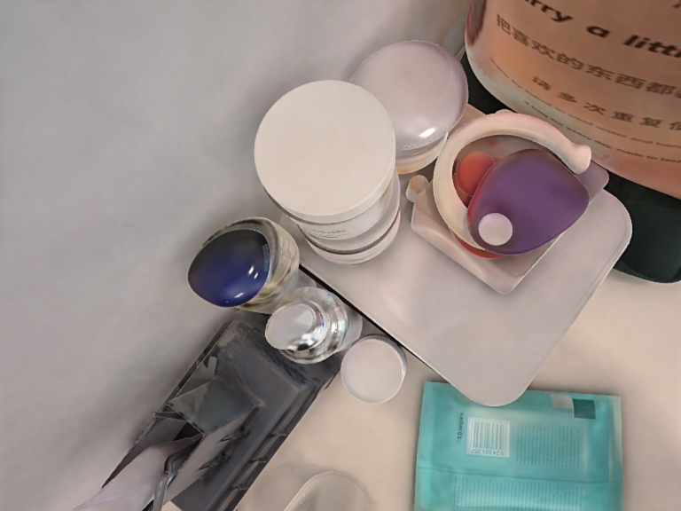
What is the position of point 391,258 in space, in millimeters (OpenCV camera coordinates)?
(33, 2, 269)

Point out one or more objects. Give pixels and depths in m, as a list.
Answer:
- cosmetic bottle [301, 314]: 0.217 m
- purple rounded teardrop [515, 192]: 0.227 m
- white jar [327, 231]: 0.199 m
- small beige cylinder [412, 186]: 0.255 m

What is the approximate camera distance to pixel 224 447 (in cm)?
30.8

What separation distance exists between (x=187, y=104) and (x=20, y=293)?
0.306ft

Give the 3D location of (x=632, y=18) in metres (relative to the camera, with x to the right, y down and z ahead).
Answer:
(0.117, -0.095, 0.167)

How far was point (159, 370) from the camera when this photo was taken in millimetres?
302

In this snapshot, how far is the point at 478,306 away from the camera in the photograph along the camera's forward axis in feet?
0.84

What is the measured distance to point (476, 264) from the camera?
0.821ft

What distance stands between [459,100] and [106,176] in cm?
18.9

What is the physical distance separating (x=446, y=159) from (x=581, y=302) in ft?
0.39

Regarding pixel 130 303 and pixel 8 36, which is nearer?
pixel 8 36

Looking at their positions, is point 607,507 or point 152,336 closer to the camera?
point 152,336

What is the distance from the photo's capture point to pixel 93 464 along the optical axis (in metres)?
0.31

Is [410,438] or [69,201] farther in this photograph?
[410,438]

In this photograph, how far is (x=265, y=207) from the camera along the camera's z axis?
27.7 centimetres

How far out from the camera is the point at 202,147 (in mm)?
185

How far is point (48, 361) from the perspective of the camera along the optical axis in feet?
0.62

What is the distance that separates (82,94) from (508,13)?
204 mm
